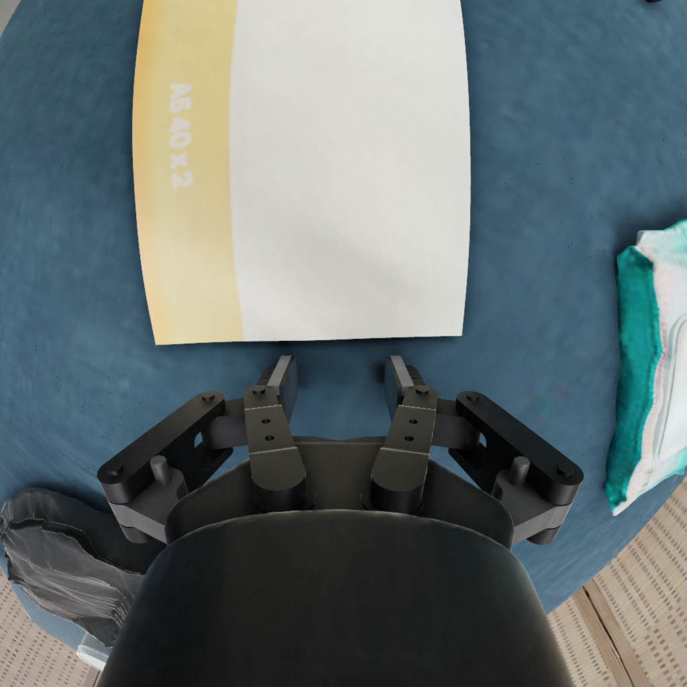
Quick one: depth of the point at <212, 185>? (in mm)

Its depth is about 138 mm.

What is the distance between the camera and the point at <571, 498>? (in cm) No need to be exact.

That's 7 cm.

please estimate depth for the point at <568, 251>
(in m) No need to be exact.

Approximately 0.16 m.

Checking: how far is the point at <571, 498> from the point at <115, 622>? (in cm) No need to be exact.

My estimate is 44 cm.

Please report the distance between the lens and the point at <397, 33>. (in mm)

It's 115 mm away.

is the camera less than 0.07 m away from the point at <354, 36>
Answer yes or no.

No

